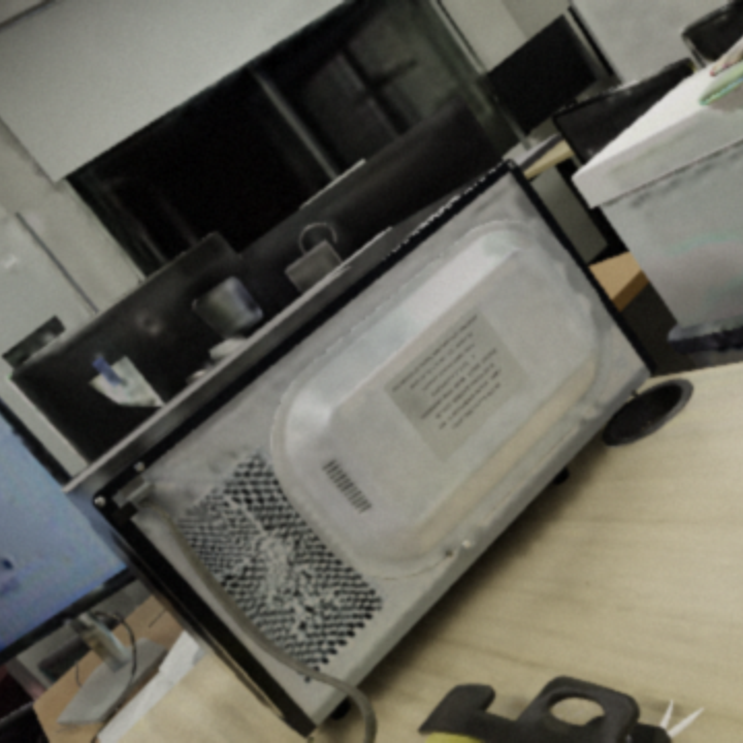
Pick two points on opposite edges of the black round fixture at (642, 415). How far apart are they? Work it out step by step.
Real span ≈ 9.5 cm
Edges: (602, 442), (691, 383)
Apparent span = √((691 − 602)² + (442 − 383)²) = 107 px
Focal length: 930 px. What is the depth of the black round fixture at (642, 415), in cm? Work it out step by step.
Distance from the camera = focal length × real span ÷ apparent span = 930 × 9.5 ÷ 107 = 82.6 cm
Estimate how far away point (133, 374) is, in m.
1.21
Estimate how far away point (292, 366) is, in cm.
70.0
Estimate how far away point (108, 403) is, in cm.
120.6
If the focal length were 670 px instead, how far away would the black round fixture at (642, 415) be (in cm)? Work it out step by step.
Distance from the camera = focal length × real span ÷ apparent span = 670 × 9.5 ÷ 107 = 59.5 cm
